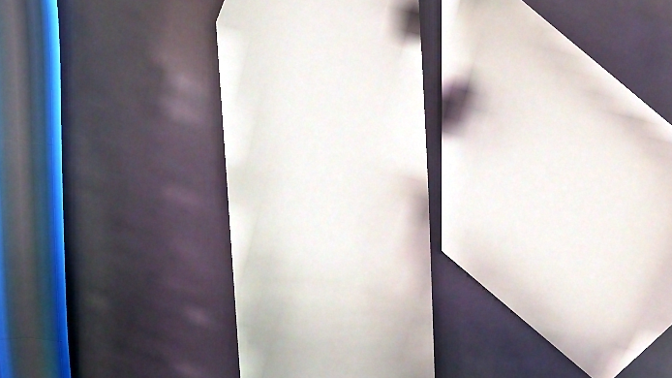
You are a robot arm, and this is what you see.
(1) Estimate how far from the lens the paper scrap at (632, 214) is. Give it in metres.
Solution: 0.113 m
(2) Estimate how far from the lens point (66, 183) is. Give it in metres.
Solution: 0.113 m
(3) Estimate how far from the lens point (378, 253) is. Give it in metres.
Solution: 0.113 m
